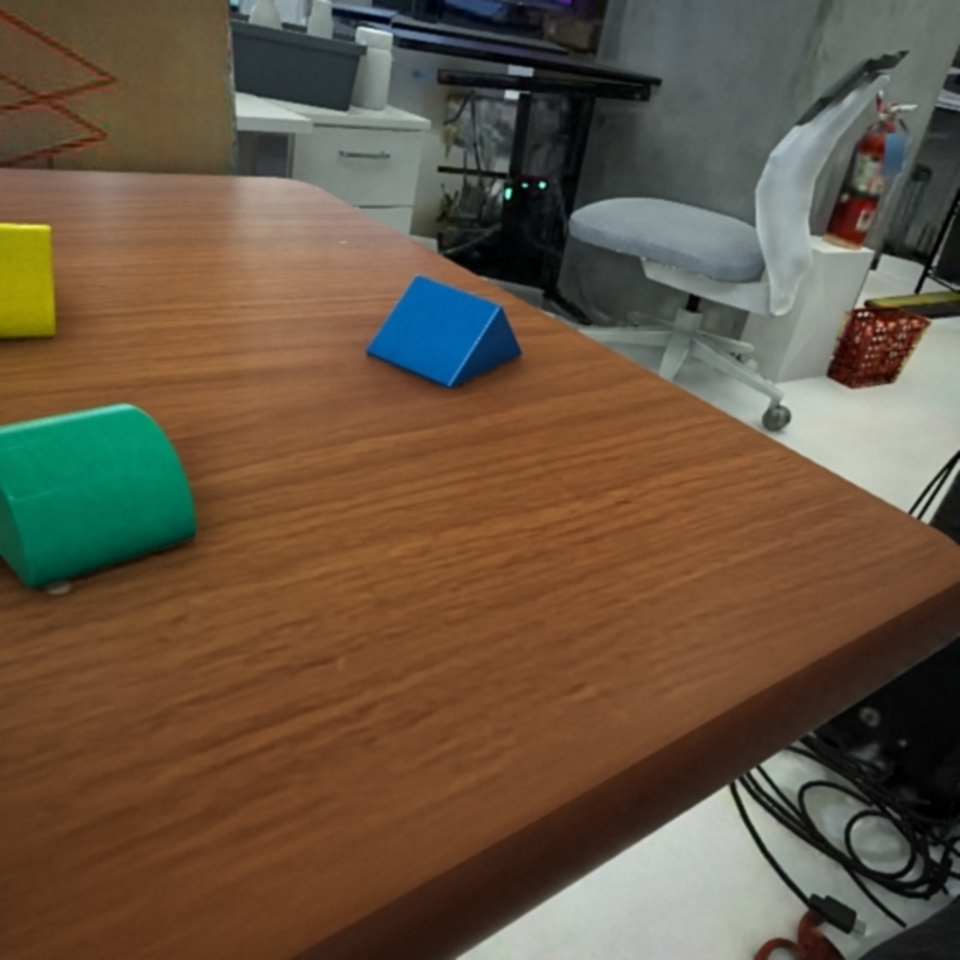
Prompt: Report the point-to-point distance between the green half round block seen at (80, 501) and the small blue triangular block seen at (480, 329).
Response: roughly 12.7 cm

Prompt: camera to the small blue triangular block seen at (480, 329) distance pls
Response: Roughly 24.3 cm from the viewpoint.

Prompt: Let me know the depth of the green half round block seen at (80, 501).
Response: Looks like 14.3 cm.

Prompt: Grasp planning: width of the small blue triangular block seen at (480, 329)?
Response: About 3.7 cm across.

